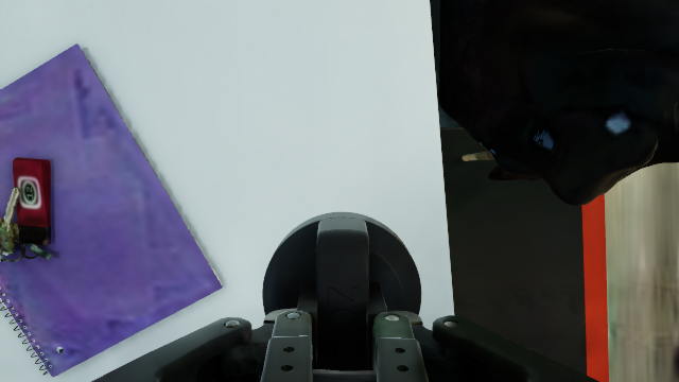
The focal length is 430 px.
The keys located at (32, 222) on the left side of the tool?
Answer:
Yes
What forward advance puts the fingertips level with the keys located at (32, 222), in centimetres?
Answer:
22.6 centimetres along the approach axis.
